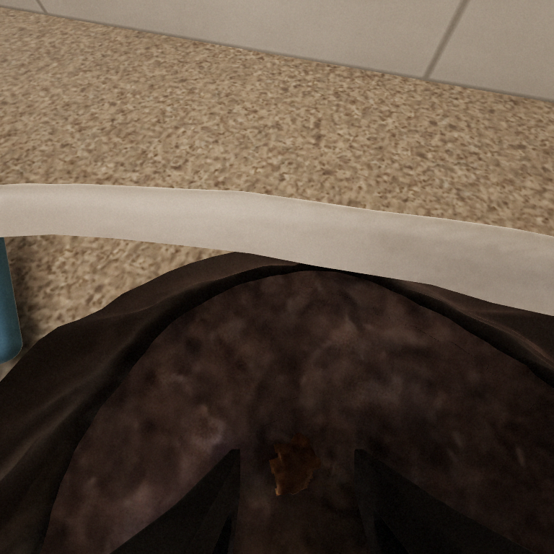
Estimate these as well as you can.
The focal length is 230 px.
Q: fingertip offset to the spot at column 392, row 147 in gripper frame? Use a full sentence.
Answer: For the tool tip to get to the spot at column 392, row 147, move it 8.9 centimetres right, 17.0 centimetres up and 11.4 centimetres forward.
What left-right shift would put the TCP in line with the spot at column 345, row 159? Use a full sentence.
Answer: The left/right gap between the gripper fingers and the spot at column 345, row 159 measures 4.9 centimetres right.
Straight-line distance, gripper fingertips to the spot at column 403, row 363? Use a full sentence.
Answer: The distance separating the spot at column 403, row 363 from the fingertips is 5.5 centimetres.
